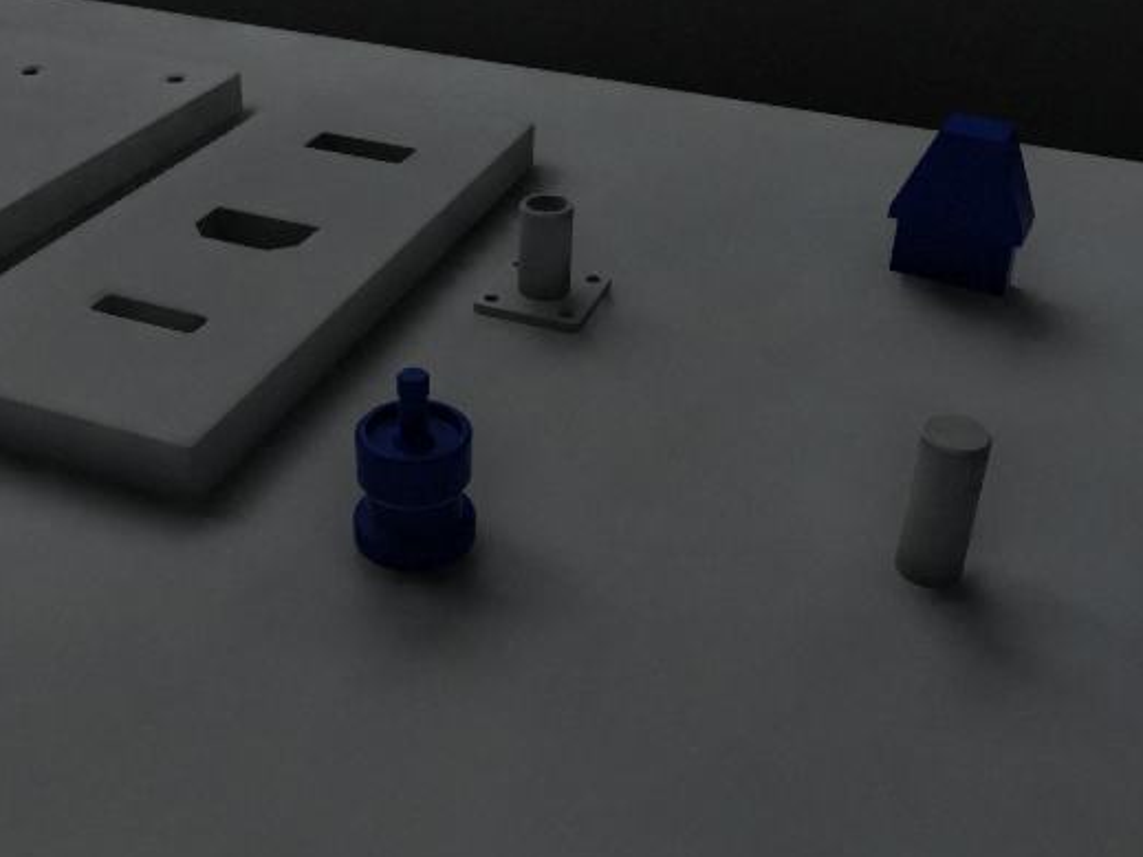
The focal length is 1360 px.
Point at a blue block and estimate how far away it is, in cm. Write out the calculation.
Position in the image: (943, 217)
Edge pixels: (944, 283), (985, 119)
Size in the image = sqrt((985 - 944)^2 + (283 - 119)^2) = 169 px
True size: about 2.7 cm
Distance from the camera = focal length * true size / size in the image = 1360 * 2.7 / 169 = 21.7 cm
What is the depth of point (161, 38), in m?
0.322
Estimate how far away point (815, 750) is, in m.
0.134
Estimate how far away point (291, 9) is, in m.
0.367
